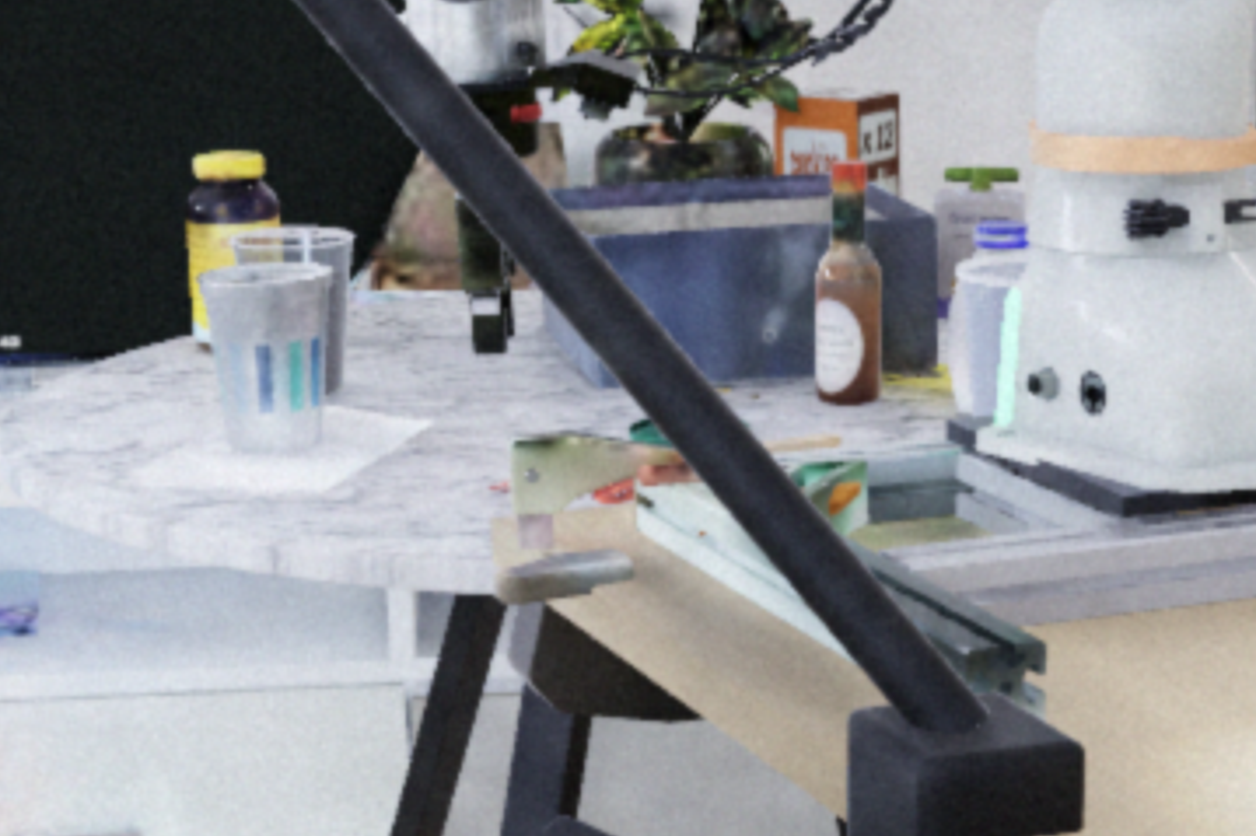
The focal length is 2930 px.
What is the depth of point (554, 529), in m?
1.618
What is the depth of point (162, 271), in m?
2.915
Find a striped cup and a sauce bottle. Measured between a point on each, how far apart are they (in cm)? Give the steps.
Striped cup: pixel (281, 411), depth ≈ 203.3 cm
Sauce bottle: pixel (848, 358), depth ≈ 215.6 cm
Gap in the image plane ≈ 40.8 cm
Depth gap = 215.6 - 203.3 = 12.3 cm
Distance = √(gap in the image plane² + depth gap²) = √(40.8² + 12.3²) = 42.6 cm
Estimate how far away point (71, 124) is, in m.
2.879
